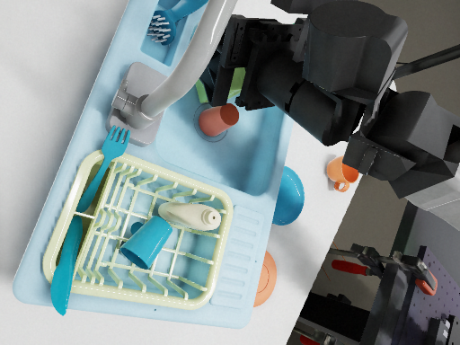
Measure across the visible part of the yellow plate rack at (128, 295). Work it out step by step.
True size ≈ 18.2 cm
Edge pixels: (62, 209), (219, 269)
Size in pixels = √((219 − 62)² + (269 − 209)²) = 168 px
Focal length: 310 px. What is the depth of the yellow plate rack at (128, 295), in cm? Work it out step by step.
Depth = focal length × true size ÷ size in pixels = 310 × 18.2 ÷ 168 = 33.6 cm
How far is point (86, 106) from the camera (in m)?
0.31
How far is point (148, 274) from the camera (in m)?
0.38
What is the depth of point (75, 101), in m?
0.39
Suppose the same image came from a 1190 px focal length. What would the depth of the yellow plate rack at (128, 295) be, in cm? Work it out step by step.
Depth = focal length × true size ÷ size in pixels = 1190 × 18.2 ÷ 168 = 128.9 cm
